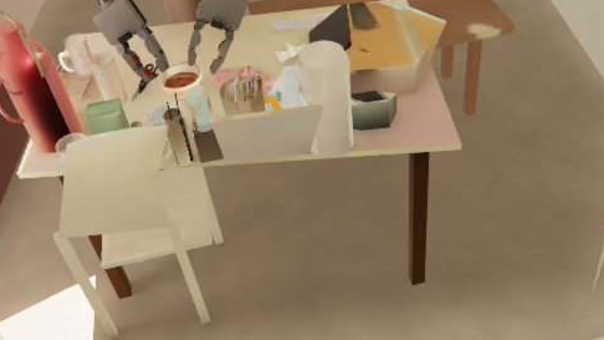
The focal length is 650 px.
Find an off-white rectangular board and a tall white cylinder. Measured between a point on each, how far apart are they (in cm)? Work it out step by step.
Off-white rectangular board: at (260, 132), depth ~ 172.7 cm
Tall white cylinder: at (320, 60), depth ~ 170.8 cm
Offset in the image plane ~ 24.7 cm
Depth offset = 172.7 - 170.8 = 1.9 cm
Total distance = sqrt(offset in the image plane**2 + depth offset**2) = sqrt(24.7**2 + 1.9**2) = 24.8 cm
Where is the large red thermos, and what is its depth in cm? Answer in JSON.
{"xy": [18, 75], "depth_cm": 184.0}
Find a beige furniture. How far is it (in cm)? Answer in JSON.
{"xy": [137, 213], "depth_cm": 195.8}
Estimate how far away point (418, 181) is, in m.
2.04
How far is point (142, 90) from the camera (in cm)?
222.4
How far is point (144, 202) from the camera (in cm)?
193.0
